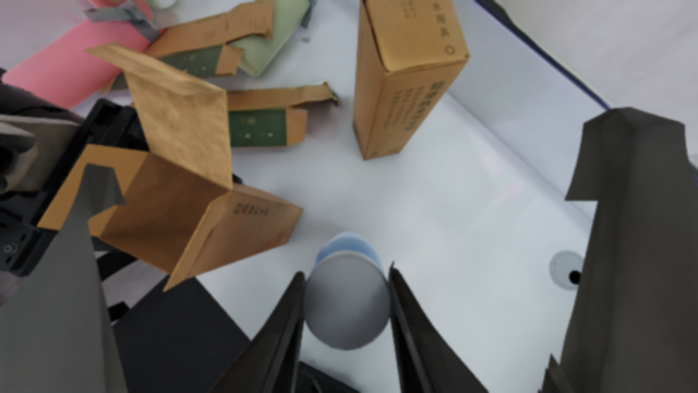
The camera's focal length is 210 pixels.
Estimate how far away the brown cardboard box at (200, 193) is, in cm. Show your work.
Actual size: about 20.6 cm
Edges: (90, 144), (292, 234)
Size in pixels = sqrt((292 - 90)^2 + (234 - 144)^2) = 221 px
Distance = focal length * actual size / size in pixels = 210 * 20.6 / 221 = 19.6 cm
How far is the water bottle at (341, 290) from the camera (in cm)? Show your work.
Actual size: about 4.1 cm
Edges: (304, 290), (389, 290)
Size in pixels = 389 - 304 = 85 px
Distance = focal length * actual size / size in pixels = 210 * 4.1 / 85 = 10.1 cm
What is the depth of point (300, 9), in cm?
33.8
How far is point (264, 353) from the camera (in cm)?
6.7
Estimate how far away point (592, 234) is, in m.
0.013
